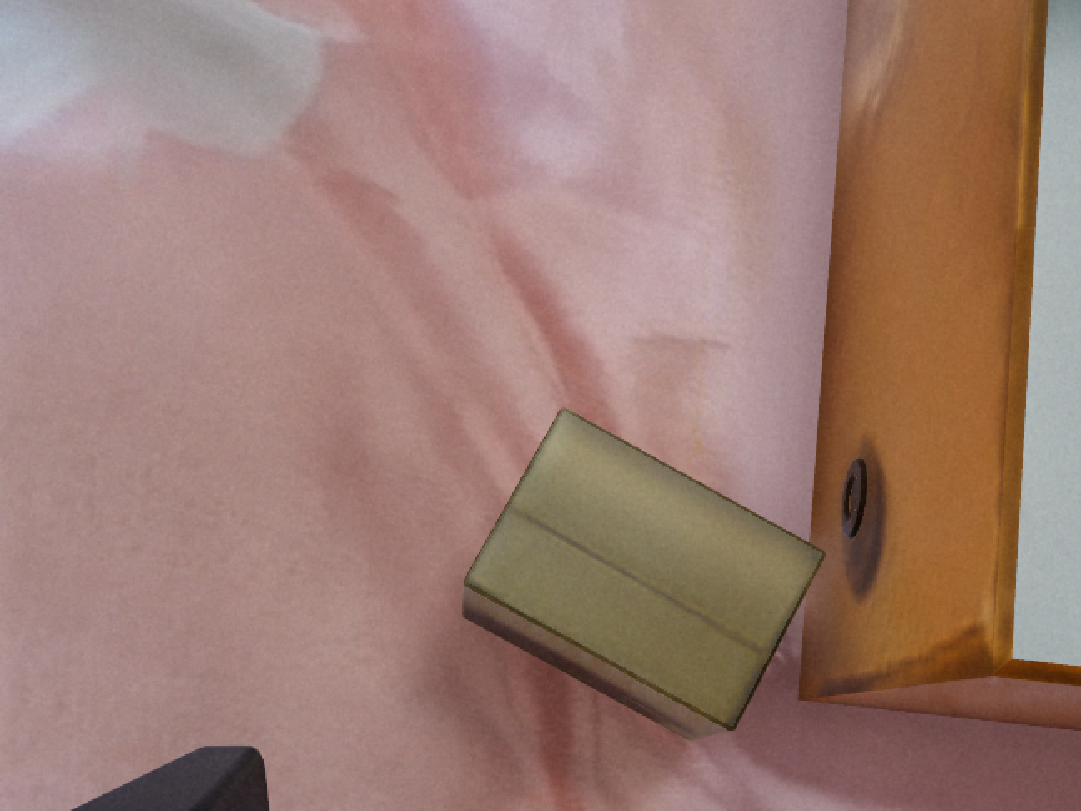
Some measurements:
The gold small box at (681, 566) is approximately 6 centimeters in width.
